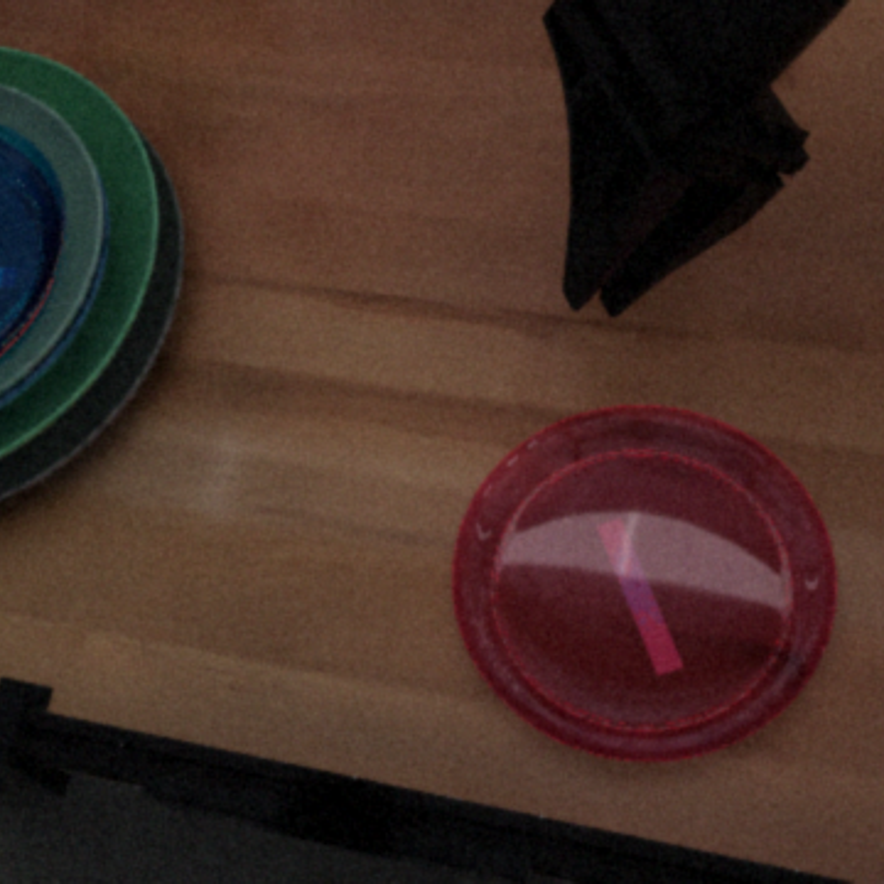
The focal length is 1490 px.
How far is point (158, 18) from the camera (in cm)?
81.7
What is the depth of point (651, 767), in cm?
60.3
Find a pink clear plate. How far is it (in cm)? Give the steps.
Pixel: (585, 617)
Endpoints: (452, 583), (836, 583)
Apparent size = 836 - 452 = 384 px
True size: about 15.8 cm
Distance = focal length * true size / apparent size = 1490 * 15.8 / 384 = 61.3 cm
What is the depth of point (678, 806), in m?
0.595
